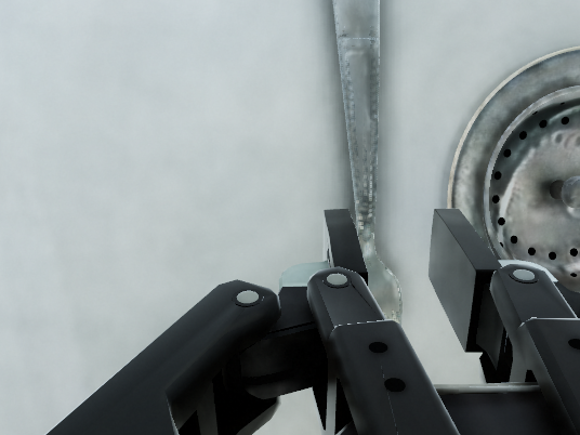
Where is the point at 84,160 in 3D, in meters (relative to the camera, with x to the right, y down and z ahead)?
(-0.072, -0.020, 0.217)

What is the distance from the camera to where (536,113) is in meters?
0.23

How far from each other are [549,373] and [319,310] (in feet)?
0.13

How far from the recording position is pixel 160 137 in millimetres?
219

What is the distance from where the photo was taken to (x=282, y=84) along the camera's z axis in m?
0.22

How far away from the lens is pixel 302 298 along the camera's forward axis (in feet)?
0.42

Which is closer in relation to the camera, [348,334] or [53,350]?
[348,334]

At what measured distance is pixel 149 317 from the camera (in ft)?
0.71

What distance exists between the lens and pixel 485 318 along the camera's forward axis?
0.441ft

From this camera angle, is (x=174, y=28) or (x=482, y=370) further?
(x=174, y=28)

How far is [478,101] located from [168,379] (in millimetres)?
175

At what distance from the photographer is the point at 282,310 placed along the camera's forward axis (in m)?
0.12

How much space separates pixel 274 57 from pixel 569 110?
0.388 feet

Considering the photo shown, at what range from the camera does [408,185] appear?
0.742ft

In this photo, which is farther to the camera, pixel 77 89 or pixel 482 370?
pixel 77 89

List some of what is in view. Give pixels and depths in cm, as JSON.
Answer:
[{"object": "fork", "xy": [351, 29], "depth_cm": 21.4}]

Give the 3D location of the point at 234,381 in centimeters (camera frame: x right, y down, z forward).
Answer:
(-1.1, 3.2, 12.1)

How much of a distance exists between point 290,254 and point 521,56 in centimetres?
11.3
